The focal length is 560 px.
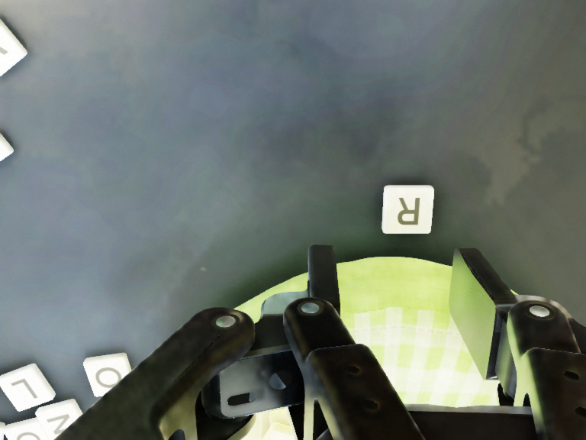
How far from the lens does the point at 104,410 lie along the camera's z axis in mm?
92

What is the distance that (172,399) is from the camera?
9.7 cm

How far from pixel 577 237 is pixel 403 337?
3.59 inches

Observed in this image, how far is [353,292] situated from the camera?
19.7cm

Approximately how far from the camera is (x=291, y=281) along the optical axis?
0.214 m

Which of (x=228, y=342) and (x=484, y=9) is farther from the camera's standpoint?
(x=484, y=9)

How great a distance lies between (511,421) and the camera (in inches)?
3.72

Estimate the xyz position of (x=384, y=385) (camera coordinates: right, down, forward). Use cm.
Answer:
(1.5, 2.7, 9.2)

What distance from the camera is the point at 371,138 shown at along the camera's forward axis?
210 millimetres

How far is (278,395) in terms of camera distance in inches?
4.86

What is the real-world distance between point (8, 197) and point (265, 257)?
4.08 inches

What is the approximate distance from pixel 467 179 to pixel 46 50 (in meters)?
0.162

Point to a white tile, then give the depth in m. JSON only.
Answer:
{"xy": [399, 210], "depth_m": 0.215}

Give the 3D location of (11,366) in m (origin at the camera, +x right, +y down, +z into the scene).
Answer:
(-0.125, 0.065, 0.249)

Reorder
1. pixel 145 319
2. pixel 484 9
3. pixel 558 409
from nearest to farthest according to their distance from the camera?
pixel 558 409 < pixel 484 9 < pixel 145 319

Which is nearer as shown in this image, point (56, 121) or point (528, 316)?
point (528, 316)

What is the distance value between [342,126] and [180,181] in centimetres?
6.5

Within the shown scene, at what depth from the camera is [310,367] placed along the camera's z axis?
0.330 feet
